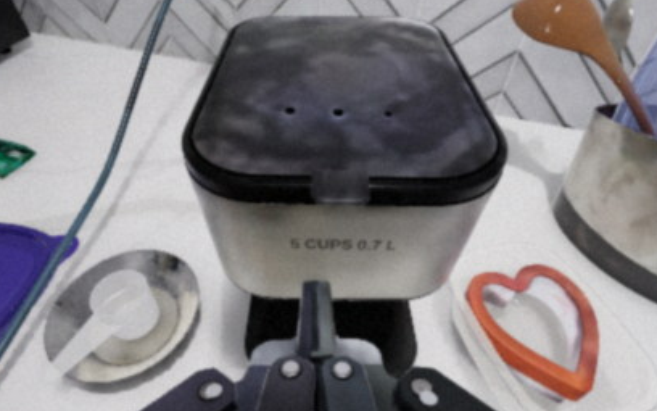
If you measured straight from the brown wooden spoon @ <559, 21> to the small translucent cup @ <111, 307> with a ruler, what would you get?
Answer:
49.6 cm
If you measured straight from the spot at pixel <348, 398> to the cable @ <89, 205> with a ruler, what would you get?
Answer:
41.3 cm
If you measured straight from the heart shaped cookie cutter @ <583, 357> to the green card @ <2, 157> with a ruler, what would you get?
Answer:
69.8 cm
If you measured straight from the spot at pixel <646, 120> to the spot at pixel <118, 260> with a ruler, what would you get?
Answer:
52.5 cm
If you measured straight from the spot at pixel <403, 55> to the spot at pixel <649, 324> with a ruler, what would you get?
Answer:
37.7 cm
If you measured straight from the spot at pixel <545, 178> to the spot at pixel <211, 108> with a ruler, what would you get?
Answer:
49.9 cm
